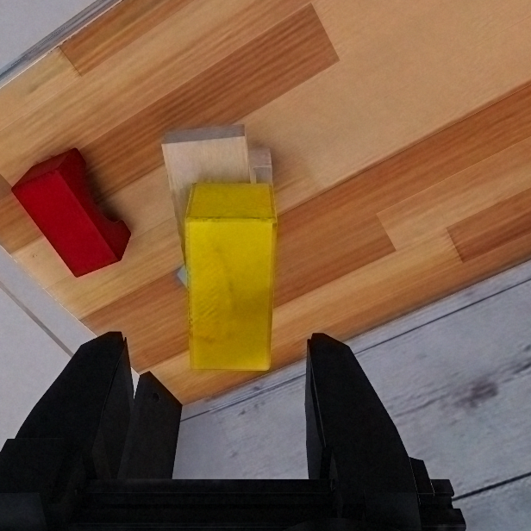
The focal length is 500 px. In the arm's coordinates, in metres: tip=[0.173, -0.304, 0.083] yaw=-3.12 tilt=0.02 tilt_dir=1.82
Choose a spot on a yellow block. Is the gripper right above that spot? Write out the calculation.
Yellow block: at (224, 246)
Spot straight below the gripper: (223, 299)
Offset right in the picture ≈ 0.001 m
Offset up in the picture ≈ 0.020 m
Picture right, in the arm's axes = (cos(yaw), sin(yaw)) = (cos(-3.12), sin(-3.12)) = (-1.000, -0.022)
Picture up, in the arm's axes = (-sin(yaw), cos(yaw)) = (0.022, -1.000)
Move = offset right × picture right + offset up × picture up = 0.001 × (-1.000, -0.022) + 0.020 × (0.022, -1.000) = (-0.001, -0.020) m
Goal = tip + move = (0.173, -0.304) + (-0.001, -0.020) = (0.172, -0.324) m
Length of the move = √((-0.001)² + (-0.020)²) = 0.02002 m
Lined up (within 0.02 m)? 0.02002 ≥ 0.02, so no
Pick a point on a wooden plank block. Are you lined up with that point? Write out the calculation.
Wooden plank block: at (194, 152)
Spot straight below the gripper: (223, 299)
Offset right in the picture ≈ -0.010 m
Offset up in the picture ≈ 0.039 m
Picture right, in the arm's axes = (cos(yaw), sin(yaw)) = (cos(-3.12), sin(-3.12)) = (-1.000, -0.022)
Picture up, in the arm's axes = (-sin(yaw), cos(yaw)) = (0.022, -1.000)
Move = offset right × picture right + offset up × picture up = -0.010 × (-1.000, -0.022) + 0.039 × (0.022, -1.000) = (0.011, -0.039) m
Goal = tip + move = (0.173, -0.304) + (0.011, -0.039) = (0.184, -0.343) m
Length of the move = √(0.011² + (-0.039)²) = 0.041 m
Lined up (within 0.02 m)? 0.041 ≥ 0.02, so no
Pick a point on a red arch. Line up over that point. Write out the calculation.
Red arch: at (67, 199)
Spot straight below the gripper: (223, 299)
Offset right in the picture ≈ -0.083 m
Offset up in the picture ≈ -0.012 m (as if seen from straight overhead; perspective puts the point's pixel above the landing spot)
Picture right, in the arm's axes = (cos(yaw), sin(yaw)) = (cos(-3.12), sin(-3.12)) = (-1.000, -0.022)
Picture up, in the arm's axes = (-sin(yaw), cos(yaw)) = (0.022, -1.000)
Move = offset right × picture right + offset up × picture up = -0.083 × (-1.000, -0.022) + (-0.012) × (0.022, -1.000) = (0.083, 0.014) m
Goal = tip + move = (0.173, -0.304) + (0.083, 0.014) = (0.256, -0.290) m
Length of the move = √(0.083² + 0.014²) = 0.084 m
Lined up before moving (within 0.02 m)? 0.084 ≥ 0.02, so no
